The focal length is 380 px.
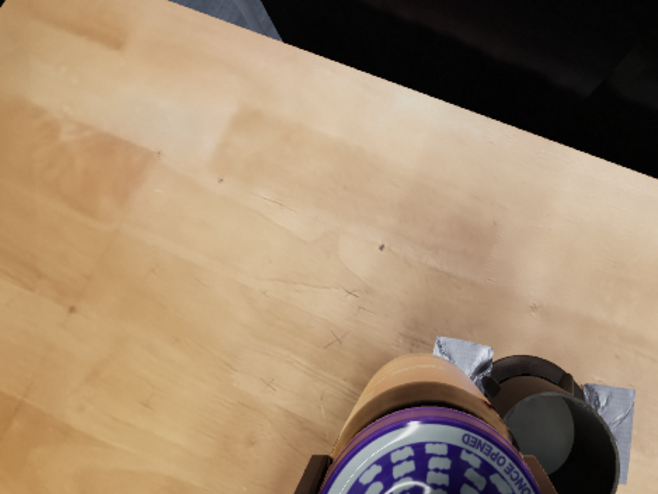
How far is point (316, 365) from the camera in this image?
1.087 feet

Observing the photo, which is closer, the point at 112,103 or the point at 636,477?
the point at 636,477

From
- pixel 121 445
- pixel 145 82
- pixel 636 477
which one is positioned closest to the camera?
pixel 636 477

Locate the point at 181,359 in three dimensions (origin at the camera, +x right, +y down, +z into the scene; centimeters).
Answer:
(-11.3, 9.0, 35.8)

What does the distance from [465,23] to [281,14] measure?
18.36 inches

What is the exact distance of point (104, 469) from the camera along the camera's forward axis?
363 mm

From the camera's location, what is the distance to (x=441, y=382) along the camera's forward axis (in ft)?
0.456

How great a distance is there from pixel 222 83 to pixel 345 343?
0.882 ft

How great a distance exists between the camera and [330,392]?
0.327 meters

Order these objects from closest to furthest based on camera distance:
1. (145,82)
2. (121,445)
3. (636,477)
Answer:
(636,477)
(121,445)
(145,82)

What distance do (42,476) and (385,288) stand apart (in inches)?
11.99

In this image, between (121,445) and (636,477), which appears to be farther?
(121,445)

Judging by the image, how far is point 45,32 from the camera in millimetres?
428

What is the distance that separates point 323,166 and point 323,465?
0.835ft

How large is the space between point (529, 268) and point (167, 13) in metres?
0.428

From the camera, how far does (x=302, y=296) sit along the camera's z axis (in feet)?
1.116

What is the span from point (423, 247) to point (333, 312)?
3.69 inches

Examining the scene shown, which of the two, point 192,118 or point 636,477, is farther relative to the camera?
point 192,118

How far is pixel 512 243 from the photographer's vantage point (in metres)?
0.301

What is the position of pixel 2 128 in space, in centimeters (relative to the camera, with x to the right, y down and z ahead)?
(-29.4, -11.7, 42.4)

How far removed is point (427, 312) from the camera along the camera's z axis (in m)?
0.314

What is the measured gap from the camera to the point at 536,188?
0.300m

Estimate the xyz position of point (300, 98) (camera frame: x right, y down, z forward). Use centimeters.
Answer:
(-2.1, -14.2, 36.0)
